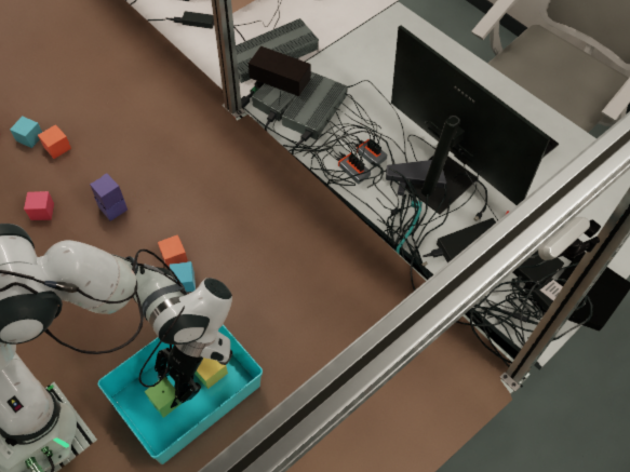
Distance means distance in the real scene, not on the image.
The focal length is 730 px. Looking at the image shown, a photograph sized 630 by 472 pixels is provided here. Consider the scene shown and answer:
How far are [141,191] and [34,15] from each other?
87.3 centimetres

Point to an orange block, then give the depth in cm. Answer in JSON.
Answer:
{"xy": [52, 137], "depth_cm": 218.1}

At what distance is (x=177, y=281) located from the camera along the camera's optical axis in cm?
161.3

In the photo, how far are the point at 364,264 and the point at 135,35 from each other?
1.16 m

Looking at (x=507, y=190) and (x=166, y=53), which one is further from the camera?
(x=166, y=53)

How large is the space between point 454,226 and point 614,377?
103.1 centimetres

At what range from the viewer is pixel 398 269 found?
203.8 cm

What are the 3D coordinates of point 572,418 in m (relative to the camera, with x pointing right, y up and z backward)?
(0.906, -0.644, -2.590)

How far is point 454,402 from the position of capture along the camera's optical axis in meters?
1.84

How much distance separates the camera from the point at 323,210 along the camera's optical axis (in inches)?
84.11

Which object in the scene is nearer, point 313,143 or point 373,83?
point 313,143

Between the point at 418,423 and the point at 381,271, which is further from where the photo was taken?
the point at 381,271

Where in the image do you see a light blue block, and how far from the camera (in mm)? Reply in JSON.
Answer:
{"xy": [29, 127], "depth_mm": 2200}

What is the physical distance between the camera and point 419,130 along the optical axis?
2310mm

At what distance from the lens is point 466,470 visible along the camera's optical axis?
2.49 m

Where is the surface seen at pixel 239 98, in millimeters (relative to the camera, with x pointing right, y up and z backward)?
(-236, 428, -2284)

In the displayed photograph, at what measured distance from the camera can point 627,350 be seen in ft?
8.96

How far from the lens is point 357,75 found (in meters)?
2.43

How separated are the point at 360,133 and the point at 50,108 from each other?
98.8 cm
